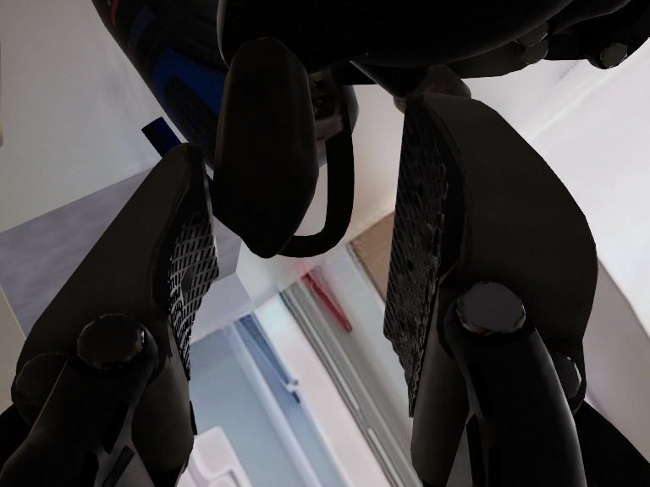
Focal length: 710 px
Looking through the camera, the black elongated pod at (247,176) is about 4.7 in away.
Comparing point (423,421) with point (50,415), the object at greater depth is point (423,421).
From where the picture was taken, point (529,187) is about 3.5 in away.
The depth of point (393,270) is 5.0 in.
